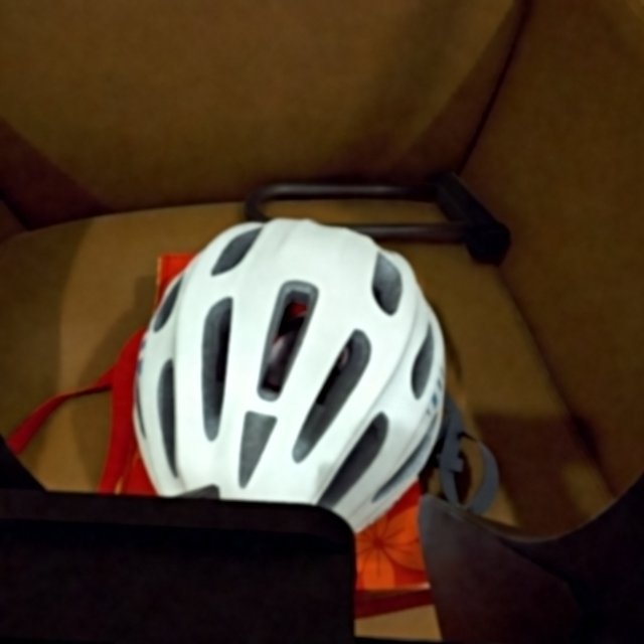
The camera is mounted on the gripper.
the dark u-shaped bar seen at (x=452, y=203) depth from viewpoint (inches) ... 22
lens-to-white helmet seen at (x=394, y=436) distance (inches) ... 11
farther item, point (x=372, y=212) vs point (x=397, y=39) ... point (x=372, y=212)
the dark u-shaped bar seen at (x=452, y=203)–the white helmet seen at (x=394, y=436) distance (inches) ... 15
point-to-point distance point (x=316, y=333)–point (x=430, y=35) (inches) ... 14
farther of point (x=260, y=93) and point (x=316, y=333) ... point (x=260, y=93)
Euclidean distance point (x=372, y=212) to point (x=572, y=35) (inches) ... 10
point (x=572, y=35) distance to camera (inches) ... 16
